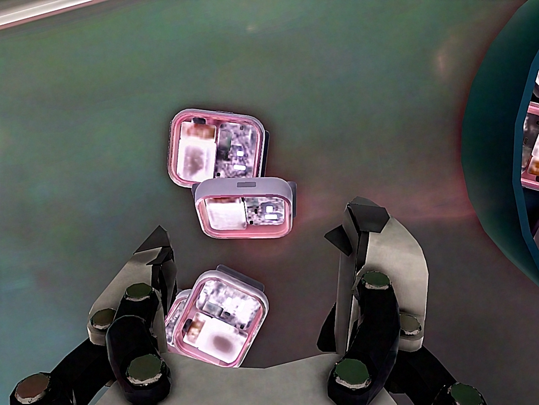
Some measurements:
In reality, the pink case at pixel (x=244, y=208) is 49 millimeters wide.
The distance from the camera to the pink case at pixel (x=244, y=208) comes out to 219 millimeters.
